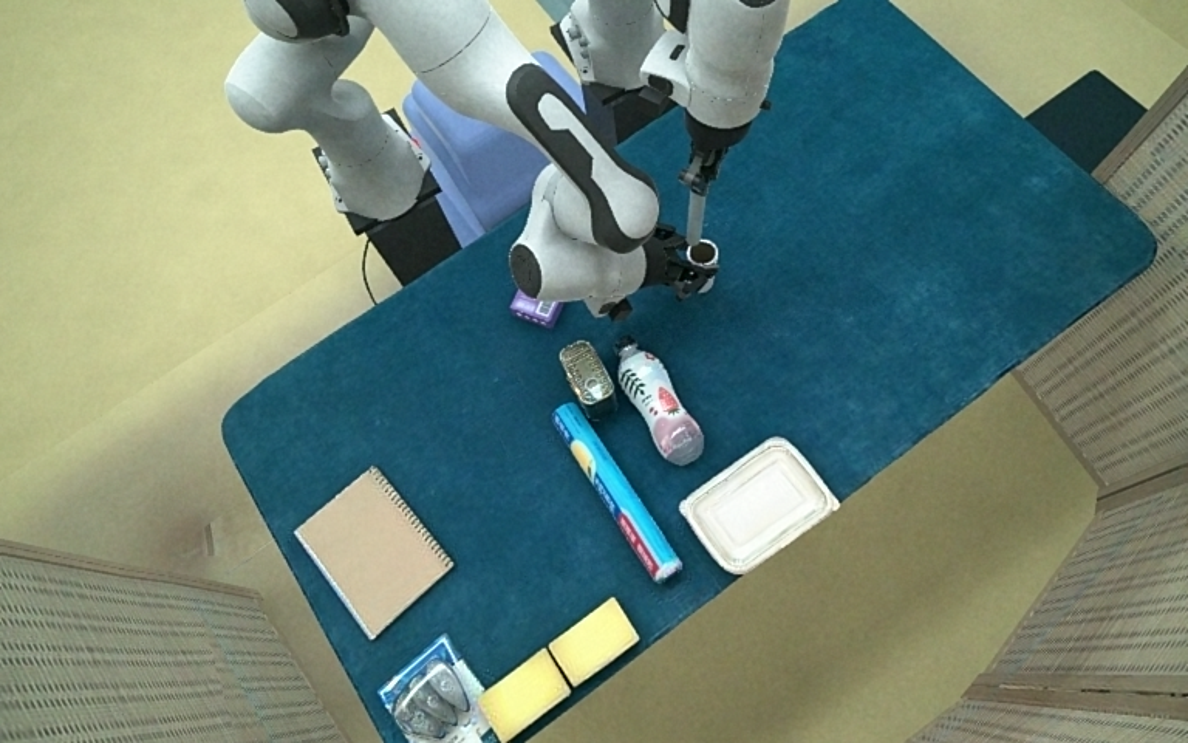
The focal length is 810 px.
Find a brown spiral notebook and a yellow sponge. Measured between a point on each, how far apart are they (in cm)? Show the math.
Brown spiral notebook: pixel (350, 542), depth ≈ 123.2 cm
Yellow sponge: pixel (503, 708), depth ≈ 110.9 cm
Gap across the image ≈ 31.7 cm
Depth gap = 123.2 - 110.9 = 12.3 cm
Total distance = √(gap across the image² + depth gap²) = √(31.7² + 12.3²) = 34.0 cm
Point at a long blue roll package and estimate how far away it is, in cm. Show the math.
Pixel: (602, 465)
Opposite edges: (558, 407), (671, 576)
Size in the image = √((671 - 558)² + (576 - 407)²) = 203 px
True size ≈ 29.9 cm
Distance = focal length · true size / size in the image = 810 · 29.9 / 203 = 119.3 cm
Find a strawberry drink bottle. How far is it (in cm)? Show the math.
Pixel: (684, 432)
Opposite edges: (625, 348), (692, 460)
Size in the image = √((692 - 625)² + (460 - 348)²) = 131 px
True size ≈ 19.9 cm
Distance = focal length · true size / size in the image = 810 · 19.9 / 131 = 123.0 cm
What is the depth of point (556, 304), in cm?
131.4
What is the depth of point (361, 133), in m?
1.25
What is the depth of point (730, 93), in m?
0.80
